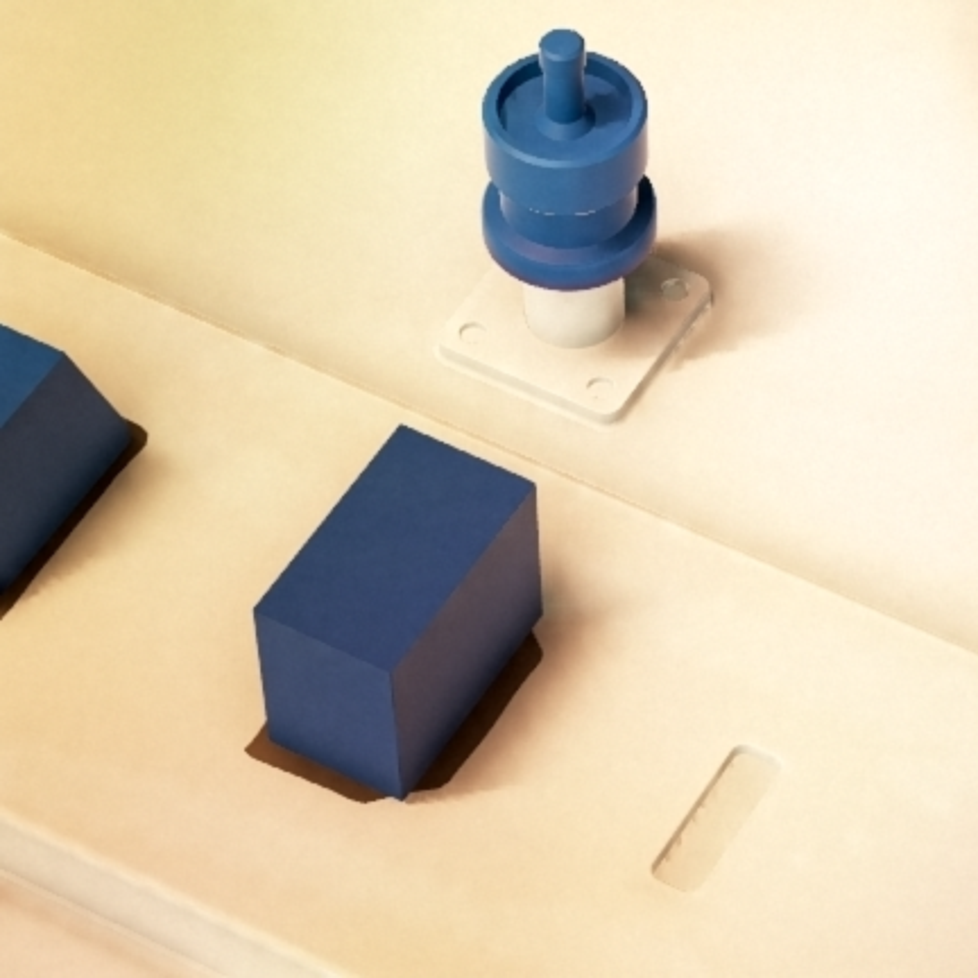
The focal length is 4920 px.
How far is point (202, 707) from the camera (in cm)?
37.8
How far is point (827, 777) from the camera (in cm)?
37.5
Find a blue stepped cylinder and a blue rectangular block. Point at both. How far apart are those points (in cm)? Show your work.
Blue stepped cylinder: pixel (564, 222), depth ~ 39.7 cm
Blue rectangular block: pixel (372, 592), depth ~ 36.5 cm
Offset across the image ~ 3.2 cm
Depth offset = 39.7 - 36.5 = 3.2 cm
Total distance = sqrt(offset across the image**2 + depth offset**2) = sqrt(3.2**2 + 3.2**2) = 4.5 cm
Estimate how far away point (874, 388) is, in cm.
41.1
